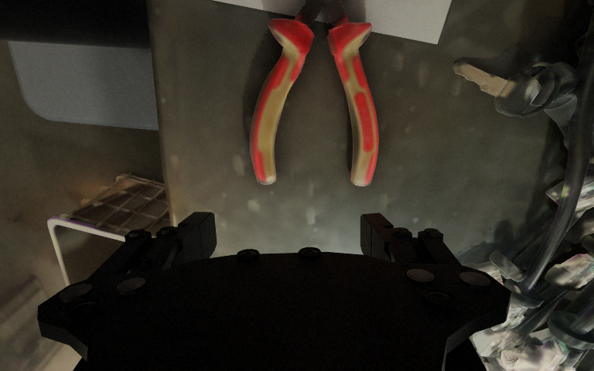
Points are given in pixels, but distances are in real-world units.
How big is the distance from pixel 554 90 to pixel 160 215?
2.861ft

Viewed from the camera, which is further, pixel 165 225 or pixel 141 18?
pixel 165 225

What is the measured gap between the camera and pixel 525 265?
7.83 inches

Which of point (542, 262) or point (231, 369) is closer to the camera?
point (231, 369)

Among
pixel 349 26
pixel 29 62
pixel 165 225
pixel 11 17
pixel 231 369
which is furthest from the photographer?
pixel 165 225

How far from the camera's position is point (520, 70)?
15.8 centimetres

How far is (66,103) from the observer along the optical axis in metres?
0.649

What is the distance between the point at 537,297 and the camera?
0.197 metres

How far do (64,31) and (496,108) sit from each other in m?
0.461

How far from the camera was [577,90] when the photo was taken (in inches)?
5.78

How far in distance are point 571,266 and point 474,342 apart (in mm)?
97

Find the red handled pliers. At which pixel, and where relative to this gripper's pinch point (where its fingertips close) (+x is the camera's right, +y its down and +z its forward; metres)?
(296, 32), offset (0.004, -0.092, 0.008)

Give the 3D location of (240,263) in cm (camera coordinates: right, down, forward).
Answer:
(-1.4, 1.9, 7.0)

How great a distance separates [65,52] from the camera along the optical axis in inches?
23.93

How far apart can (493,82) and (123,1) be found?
498 millimetres

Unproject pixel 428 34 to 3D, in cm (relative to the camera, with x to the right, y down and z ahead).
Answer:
(6.8, -7.9, 15.2)

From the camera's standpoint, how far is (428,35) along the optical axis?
152 mm

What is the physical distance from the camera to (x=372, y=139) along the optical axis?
16.2 centimetres
